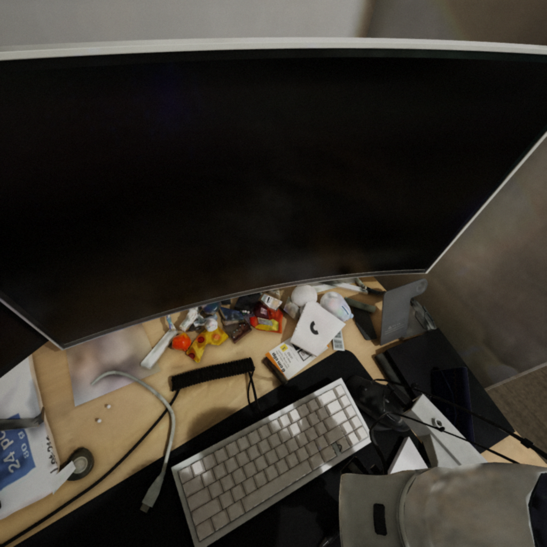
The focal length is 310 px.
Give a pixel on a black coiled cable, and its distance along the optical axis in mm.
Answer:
[184,380], 570 mm

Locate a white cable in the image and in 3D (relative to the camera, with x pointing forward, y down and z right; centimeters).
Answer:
(152, 490), at (47.9, 33.3, -18.6)

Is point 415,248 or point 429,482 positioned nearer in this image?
point 429,482

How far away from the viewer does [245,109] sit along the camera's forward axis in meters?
0.31

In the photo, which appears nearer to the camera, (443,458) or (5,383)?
(443,458)

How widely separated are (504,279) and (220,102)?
62.8 cm

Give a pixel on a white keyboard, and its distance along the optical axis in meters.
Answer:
(274, 455), 0.502 meters

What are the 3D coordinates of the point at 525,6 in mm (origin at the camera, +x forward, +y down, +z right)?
(441, -379, 357)

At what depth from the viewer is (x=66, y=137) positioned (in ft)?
0.89

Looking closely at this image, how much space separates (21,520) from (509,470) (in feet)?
2.06

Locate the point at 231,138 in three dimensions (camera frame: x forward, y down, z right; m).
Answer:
(0.328, -0.143, -0.045)

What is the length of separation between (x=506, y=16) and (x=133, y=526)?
0.94 metres

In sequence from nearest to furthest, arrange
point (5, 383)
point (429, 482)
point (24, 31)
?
point (429, 482), point (24, 31), point (5, 383)

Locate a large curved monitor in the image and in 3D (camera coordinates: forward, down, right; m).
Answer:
(110, 182), at (0.321, -0.094, -0.168)

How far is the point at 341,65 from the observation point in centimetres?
30.0

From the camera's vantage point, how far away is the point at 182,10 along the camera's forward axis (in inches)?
18.22

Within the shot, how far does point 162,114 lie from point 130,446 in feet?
1.69

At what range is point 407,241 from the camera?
576mm

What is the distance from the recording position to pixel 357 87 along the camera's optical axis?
0.32 meters

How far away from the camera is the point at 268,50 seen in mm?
272

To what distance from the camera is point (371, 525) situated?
0.875 feet
